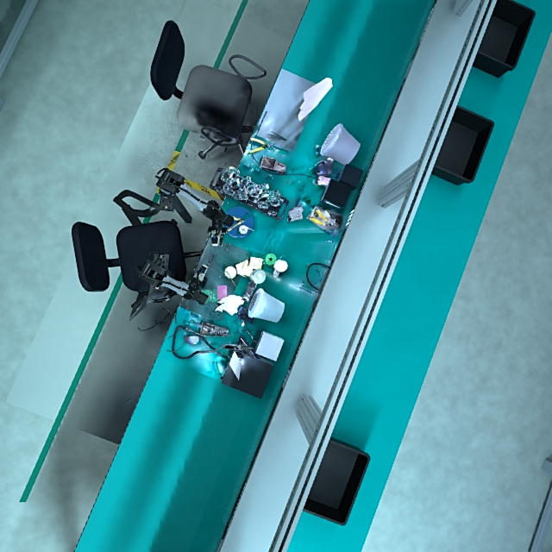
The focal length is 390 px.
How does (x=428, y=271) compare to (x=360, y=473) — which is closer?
(x=360, y=473)

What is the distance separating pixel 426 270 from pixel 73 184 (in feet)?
8.696

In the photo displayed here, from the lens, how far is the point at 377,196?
1763 mm

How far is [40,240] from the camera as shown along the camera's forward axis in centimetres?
294.8

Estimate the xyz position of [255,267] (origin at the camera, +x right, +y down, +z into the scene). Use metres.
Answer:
(-0.118, -0.048, 2.241)

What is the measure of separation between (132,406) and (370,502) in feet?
5.962

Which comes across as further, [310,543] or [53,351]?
[53,351]

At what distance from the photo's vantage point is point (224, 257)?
7.312 feet

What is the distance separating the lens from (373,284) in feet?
4.451

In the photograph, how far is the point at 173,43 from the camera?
7.379ft

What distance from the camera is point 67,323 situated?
9.627ft

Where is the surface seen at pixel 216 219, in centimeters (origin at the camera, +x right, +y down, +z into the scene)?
(-30.9, -29.6, 202.1)

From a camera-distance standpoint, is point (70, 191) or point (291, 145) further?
point (70, 191)

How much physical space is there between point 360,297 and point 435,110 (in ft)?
3.110

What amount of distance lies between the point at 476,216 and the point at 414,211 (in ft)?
4.178

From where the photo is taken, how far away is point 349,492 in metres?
2.156

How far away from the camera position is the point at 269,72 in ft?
10.387

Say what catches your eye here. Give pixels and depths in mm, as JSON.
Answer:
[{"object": "whitish grey tapered container", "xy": [258, 310], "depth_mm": 2072}]
